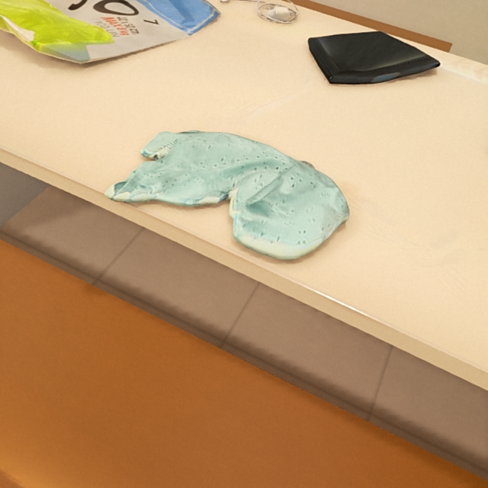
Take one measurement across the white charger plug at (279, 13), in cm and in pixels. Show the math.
Physical size: about 6.0 cm
Opposite edges: (267, 12), (289, 15)
Apparent size = sqrt((289 - 267)^2 + (15 - 12)^2) = 22 px
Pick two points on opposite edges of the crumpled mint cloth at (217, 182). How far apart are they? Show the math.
Physical size: about 38.2 cm
Opposite edges: (141, 155), (339, 226)
Apparent size = sqrt((339 - 141)^2 + (226 - 155)^2) = 210 px
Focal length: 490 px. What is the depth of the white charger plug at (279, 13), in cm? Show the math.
Depth = focal length * physical size / apparent size = 490 * 6.0 / 22 = 133.6 cm
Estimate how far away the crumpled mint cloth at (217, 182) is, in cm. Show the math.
Depth = focal length * physical size / apparent size = 490 * 38.2 / 210 = 89.1 cm
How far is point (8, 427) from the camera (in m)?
0.787
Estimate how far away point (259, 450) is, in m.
0.800
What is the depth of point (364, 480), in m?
0.784
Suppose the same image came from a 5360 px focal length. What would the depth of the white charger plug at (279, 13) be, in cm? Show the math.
Depth = focal length * physical size / apparent size = 5360 * 6.0 / 22 = 1461.8 cm
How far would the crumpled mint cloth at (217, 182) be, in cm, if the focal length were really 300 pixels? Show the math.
Depth = focal length * physical size / apparent size = 300 * 38.2 / 210 = 54.6 cm
